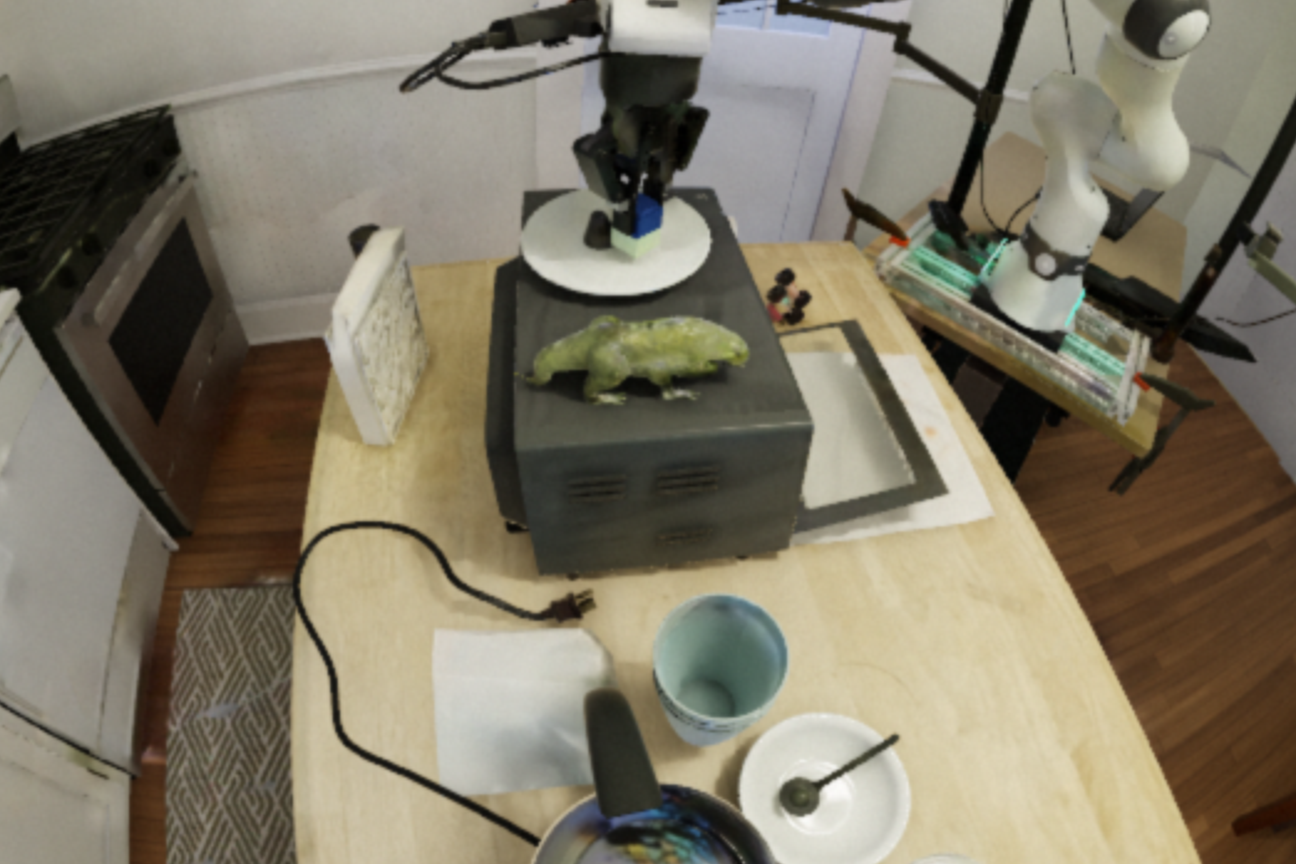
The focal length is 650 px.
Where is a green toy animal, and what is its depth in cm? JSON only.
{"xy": [594, 351], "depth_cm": 42.5}
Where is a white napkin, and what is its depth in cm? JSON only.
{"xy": [530, 698], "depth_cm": 49.0}
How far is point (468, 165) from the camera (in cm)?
171.0
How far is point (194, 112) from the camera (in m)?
1.27
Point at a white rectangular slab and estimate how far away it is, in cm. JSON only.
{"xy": [381, 343], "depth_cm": 59.2}
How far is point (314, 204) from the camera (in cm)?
162.5
